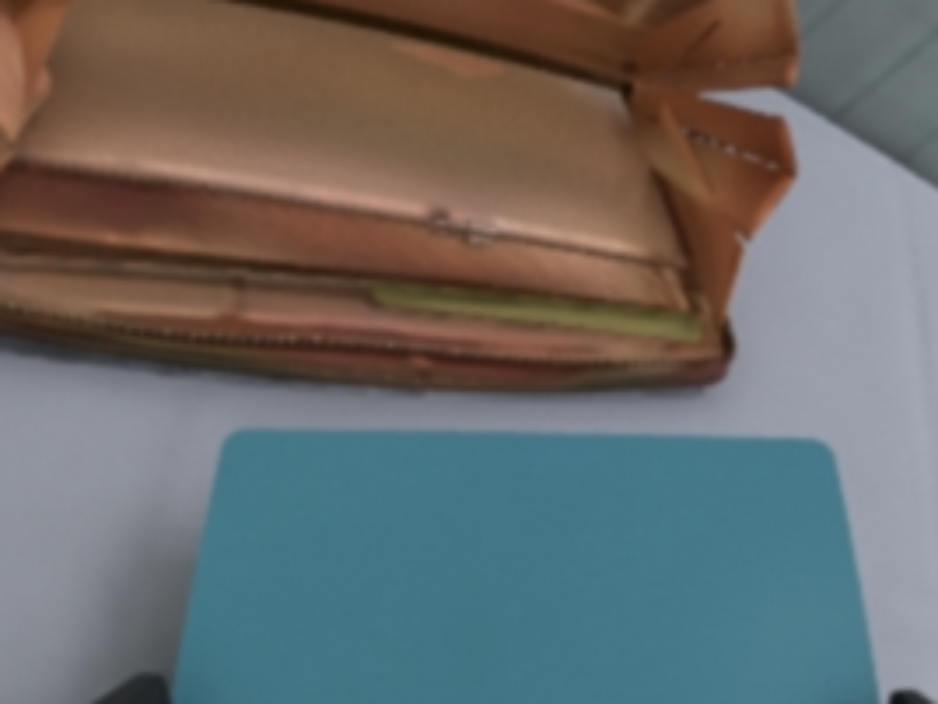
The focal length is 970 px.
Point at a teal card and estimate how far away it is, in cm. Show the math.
Position in the image: (729, 681)
Opposite edges: (185, 625), (867, 635)
Apparent size = √((867 - 185)² + (635 - 625)²) = 682 px
Real size ≈ 8.6 cm
Distance from the camera = focal length · real size / apparent size = 970 · 8.6 / 682 = 12.2 cm
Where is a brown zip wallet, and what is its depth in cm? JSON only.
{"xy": [155, 26], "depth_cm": 19.4}
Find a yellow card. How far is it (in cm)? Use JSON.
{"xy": [477, 302], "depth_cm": 21.5}
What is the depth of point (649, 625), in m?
0.118
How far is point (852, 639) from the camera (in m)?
0.116
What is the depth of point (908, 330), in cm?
29.7
